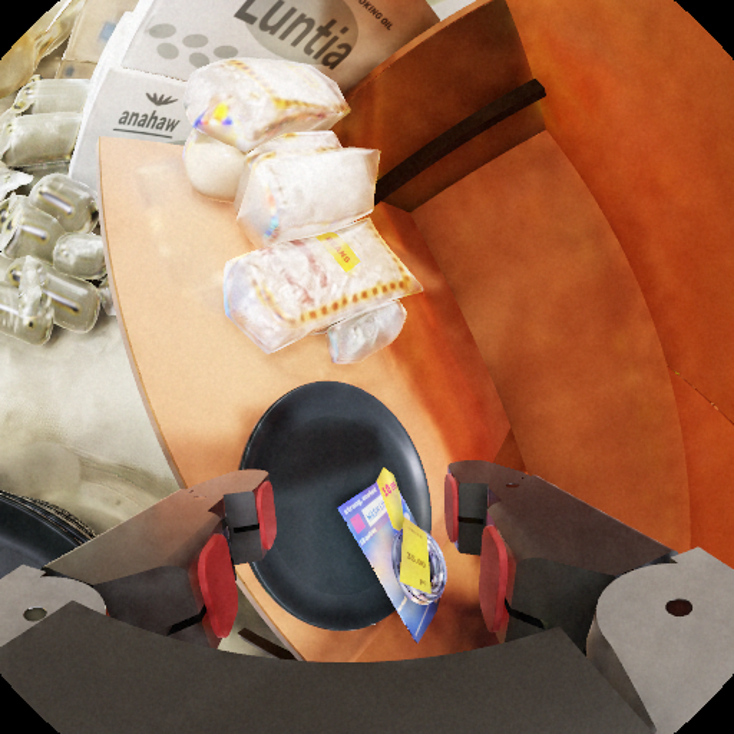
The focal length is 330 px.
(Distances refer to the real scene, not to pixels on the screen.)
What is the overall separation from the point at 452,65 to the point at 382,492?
23.73 inches

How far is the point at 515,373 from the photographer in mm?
767

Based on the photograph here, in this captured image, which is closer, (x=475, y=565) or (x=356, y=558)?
(x=356, y=558)

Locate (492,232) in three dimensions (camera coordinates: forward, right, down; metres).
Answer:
(0.723, 0.307, -0.329)

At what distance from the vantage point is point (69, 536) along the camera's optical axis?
12.5 centimetres

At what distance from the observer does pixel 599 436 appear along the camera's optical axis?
0.664m

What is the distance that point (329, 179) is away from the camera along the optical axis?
0.983 feet

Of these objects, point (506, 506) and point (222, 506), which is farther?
point (222, 506)

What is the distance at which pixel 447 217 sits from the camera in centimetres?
77.6

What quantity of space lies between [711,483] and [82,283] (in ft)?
3.437

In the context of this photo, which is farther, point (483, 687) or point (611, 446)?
point (611, 446)

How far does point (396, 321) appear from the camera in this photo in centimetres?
37.6

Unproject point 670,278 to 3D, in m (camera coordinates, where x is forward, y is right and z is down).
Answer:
(0.340, 0.464, -0.135)

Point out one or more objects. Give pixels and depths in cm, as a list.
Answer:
- bag containing beans [271,286]: 27.3 cm
- washing line coil [396,559]: 29.5 cm

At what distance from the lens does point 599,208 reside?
559mm

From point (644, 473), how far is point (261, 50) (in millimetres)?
1121

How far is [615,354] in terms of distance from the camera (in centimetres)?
61.3

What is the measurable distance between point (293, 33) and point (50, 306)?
44.7cm
